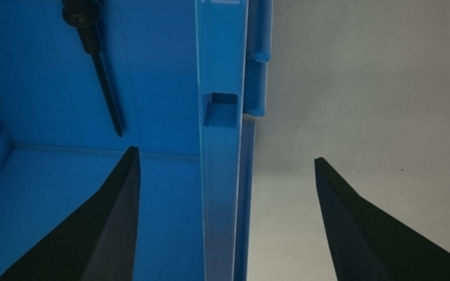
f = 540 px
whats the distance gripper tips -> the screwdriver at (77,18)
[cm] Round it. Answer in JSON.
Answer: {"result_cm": 9}
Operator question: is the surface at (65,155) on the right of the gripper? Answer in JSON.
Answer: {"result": false}
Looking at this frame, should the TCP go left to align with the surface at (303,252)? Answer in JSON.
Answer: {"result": false}
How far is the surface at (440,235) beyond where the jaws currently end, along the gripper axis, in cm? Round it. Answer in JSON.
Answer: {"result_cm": 13}
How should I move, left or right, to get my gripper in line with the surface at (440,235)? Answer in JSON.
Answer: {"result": "right"}
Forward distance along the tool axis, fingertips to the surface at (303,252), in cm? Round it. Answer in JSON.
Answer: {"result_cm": 15}
